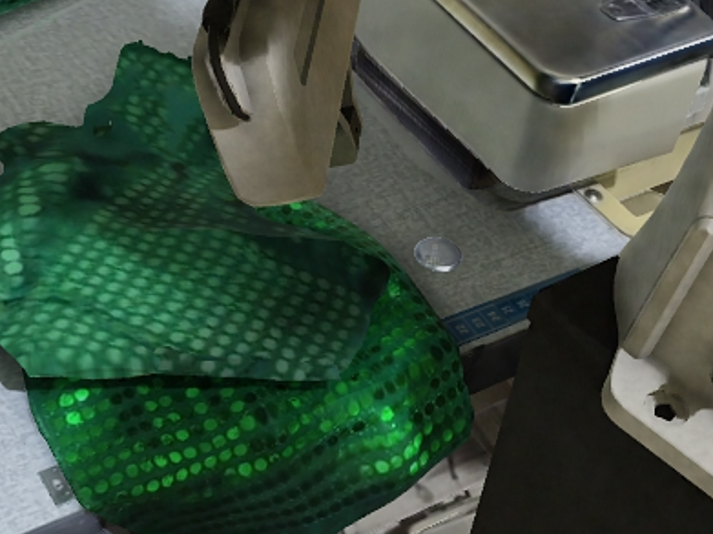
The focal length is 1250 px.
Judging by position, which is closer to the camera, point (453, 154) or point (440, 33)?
point (440, 33)

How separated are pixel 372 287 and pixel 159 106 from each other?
0.593 feet

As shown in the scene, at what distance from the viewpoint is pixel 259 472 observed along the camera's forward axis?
0.566 meters

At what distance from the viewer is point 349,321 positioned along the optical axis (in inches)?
23.23

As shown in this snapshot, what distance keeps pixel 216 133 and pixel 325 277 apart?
0.428 feet

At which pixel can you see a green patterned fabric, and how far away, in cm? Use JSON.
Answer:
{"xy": [152, 287], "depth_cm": 58.3}

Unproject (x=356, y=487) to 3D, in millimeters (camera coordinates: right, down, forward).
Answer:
(0, 103, 588)

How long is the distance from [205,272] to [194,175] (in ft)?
0.322

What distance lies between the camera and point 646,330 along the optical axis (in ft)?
1.512

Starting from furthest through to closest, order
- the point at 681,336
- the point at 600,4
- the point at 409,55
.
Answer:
the point at 409,55
the point at 600,4
the point at 681,336

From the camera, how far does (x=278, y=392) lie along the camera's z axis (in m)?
0.576

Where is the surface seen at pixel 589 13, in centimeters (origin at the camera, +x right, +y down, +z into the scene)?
(12.3, -13.3, 65.8)

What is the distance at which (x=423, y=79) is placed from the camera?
0.705 metres

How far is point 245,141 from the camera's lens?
1.612 ft

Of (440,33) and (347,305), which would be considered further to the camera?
(440,33)

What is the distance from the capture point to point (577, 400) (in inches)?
20.57

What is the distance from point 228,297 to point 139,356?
0.052m

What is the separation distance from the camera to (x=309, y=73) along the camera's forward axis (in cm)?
51.3
